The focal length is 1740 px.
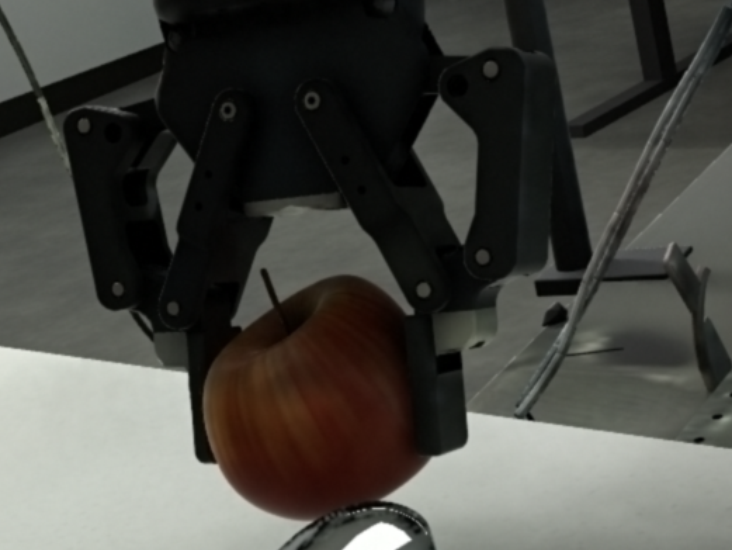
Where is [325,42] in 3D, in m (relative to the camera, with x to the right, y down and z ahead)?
(-0.011, -0.061, 0.459)

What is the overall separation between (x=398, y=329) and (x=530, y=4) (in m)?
0.675

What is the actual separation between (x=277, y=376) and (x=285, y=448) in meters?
0.019

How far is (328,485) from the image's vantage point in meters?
0.448

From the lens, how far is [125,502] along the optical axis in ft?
2.108

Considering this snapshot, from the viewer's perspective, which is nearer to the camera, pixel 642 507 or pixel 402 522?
pixel 402 522

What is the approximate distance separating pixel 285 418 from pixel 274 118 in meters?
0.082

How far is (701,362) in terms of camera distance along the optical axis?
3.051 feet

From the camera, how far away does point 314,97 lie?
0.453 meters

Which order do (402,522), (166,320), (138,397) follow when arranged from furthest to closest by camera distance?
(138,397) → (166,320) → (402,522)

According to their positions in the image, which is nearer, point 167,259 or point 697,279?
point 167,259

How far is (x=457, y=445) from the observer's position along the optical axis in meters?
0.462

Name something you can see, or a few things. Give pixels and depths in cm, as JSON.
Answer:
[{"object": "red apple", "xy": [316, 356], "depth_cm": 44.7}]

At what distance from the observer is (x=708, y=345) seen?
938 millimetres

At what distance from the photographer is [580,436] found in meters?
0.603

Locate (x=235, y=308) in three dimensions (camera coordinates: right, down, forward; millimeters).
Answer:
(-38, 10, 499)

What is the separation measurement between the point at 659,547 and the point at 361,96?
0.167 m

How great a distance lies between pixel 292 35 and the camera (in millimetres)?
463
